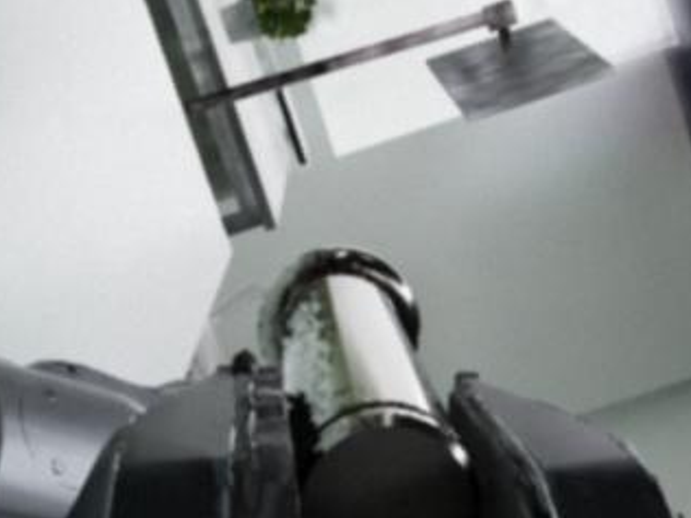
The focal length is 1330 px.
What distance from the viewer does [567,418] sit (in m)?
0.090

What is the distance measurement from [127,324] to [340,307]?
102.6cm

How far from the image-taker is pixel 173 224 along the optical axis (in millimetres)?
1592

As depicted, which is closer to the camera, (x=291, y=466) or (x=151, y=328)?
(x=291, y=466)

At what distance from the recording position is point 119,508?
70 millimetres

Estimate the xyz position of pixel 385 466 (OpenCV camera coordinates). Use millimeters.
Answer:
(3, 13, 83)

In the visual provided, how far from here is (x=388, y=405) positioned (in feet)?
0.283

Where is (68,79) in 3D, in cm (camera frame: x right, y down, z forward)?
(-25.8, -16.7, 122.5)

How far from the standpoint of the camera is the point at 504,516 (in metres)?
0.079

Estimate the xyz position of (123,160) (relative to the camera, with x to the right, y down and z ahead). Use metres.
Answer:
(-0.233, -0.103, 1.380)

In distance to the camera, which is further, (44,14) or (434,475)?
(44,14)

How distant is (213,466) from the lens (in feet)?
0.245

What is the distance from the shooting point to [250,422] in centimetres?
8.3

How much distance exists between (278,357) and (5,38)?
3.075ft

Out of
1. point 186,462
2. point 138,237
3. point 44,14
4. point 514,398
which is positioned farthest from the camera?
point 138,237

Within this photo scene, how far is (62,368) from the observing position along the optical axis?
300mm

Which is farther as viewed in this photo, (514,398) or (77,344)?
(77,344)

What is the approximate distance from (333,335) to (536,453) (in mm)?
31

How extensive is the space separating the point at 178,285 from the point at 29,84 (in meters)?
0.457

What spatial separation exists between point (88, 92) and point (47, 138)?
26.6cm

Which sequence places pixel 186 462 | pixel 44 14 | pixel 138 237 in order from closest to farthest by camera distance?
pixel 186 462
pixel 44 14
pixel 138 237

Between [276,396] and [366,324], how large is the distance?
0.021 meters

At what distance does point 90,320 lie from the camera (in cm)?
99.5
